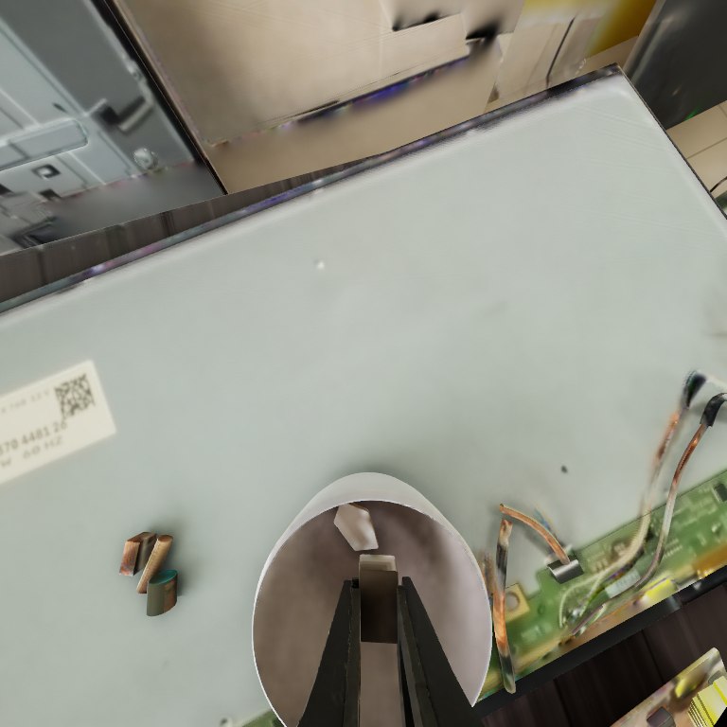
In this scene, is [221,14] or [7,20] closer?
[7,20]

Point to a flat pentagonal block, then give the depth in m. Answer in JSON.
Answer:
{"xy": [350, 522], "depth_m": 0.133}

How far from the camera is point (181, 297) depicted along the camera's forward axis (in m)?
0.17

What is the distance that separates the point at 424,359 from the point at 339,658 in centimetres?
12.7

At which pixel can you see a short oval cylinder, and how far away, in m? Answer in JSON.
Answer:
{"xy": [167, 593], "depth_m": 0.134}

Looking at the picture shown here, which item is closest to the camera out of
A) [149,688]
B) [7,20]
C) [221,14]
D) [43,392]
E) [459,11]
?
[149,688]

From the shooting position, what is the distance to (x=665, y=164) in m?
0.18

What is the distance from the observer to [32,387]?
15.7 centimetres

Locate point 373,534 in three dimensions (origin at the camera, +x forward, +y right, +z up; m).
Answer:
(0.132, 0.005, -0.082)

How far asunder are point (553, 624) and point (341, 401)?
0.518ft

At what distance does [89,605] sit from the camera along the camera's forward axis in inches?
5.57

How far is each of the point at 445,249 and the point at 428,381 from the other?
0.273ft

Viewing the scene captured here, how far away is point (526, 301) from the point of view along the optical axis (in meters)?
0.17

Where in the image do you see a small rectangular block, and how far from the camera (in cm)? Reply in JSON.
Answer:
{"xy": [145, 544], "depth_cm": 13.9}

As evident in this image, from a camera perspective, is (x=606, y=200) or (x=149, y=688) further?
(x=606, y=200)

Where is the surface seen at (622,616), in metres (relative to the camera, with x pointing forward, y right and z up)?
(0.141, 0.133, -0.130)

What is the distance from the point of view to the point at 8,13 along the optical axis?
0.18 m

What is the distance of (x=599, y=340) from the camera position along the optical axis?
162 mm

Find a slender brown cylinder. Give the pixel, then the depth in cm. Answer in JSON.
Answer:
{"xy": [155, 568], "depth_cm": 13.9}

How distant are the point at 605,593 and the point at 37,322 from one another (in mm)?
351

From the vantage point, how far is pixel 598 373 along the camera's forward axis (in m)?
0.16
